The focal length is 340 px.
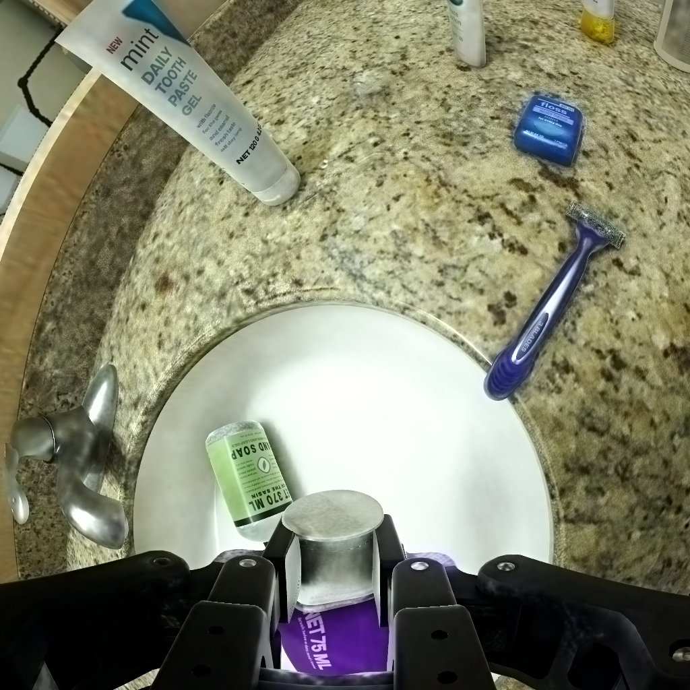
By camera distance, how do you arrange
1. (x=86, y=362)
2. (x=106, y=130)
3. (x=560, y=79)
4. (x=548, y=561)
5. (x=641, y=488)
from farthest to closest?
(x=86, y=362) > (x=106, y=130) > (x=560, y=79) > (x=548, y=561) > (x=641, y=488)

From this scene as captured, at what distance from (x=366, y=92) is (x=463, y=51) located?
9.2 centimetres

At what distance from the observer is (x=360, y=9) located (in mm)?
270

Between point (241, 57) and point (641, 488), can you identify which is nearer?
point (641, 488)

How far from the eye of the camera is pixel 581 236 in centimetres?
14.6

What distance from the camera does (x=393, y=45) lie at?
0.24 m

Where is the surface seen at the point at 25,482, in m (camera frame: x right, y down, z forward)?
(-0.349, 0.150, 0.236)

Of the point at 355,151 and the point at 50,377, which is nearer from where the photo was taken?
the point at 355,151

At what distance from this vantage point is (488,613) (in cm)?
5.1

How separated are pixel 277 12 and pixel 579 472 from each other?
1.906ft

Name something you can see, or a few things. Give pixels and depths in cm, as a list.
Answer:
- blue floss container [555, 126]: 15.8 cm
- green soap bottle [244, 461]: 31.3 cm
- dark blue razor [557, 294]: 14.3 cm
- faucet handle [39, 443]: 20.3 cm
- tap [77, 480]: 18.5 cm

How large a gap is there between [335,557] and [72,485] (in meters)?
0.22

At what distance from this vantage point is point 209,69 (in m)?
0.14

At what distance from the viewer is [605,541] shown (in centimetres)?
12.8

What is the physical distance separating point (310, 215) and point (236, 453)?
231 millimetres

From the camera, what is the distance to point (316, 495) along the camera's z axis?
11.0 centimetres

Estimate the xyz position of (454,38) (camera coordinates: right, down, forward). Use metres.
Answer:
(0.090, -0.253, 0.192)

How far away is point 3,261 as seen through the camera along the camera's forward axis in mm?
181
